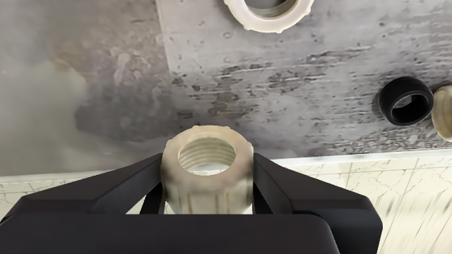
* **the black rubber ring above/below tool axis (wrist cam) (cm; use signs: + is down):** -1.9
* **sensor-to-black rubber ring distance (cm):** 19.2
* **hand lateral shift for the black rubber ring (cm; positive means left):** -9.8
